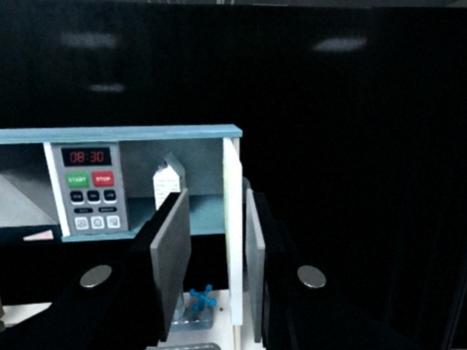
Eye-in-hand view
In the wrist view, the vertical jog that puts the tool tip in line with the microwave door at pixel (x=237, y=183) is 0.3 centimetres up.
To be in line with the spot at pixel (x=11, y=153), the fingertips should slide 31.9 centimetres left.
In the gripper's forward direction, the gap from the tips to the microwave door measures 3.9 centimetres.
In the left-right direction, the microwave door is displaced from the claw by 1.1 centimetres right.
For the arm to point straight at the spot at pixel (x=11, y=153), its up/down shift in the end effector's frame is 1.4 centimetres down.
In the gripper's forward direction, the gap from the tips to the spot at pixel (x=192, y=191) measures 28.4 centimetres.
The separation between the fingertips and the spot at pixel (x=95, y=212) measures 25.5 centimetres.
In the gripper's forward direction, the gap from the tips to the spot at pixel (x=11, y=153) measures 20.2 centimetres.
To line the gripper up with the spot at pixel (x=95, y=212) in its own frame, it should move 17.8 centimetres left and 8.6 centimetres down.
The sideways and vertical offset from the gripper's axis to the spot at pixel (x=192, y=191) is 7.1 centimetres left and 11.1 centimetres down.
